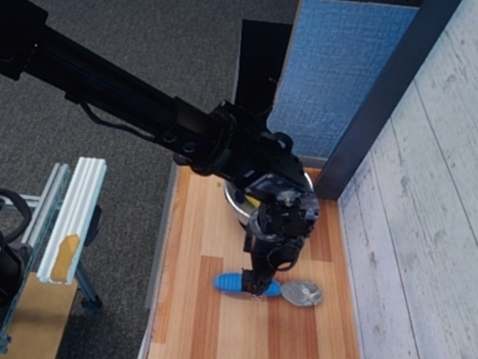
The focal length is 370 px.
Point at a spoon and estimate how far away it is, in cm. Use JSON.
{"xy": [307, 290], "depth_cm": 46.3}
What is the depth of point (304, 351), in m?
0.423
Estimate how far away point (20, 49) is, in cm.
17.5
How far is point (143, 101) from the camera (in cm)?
21.1
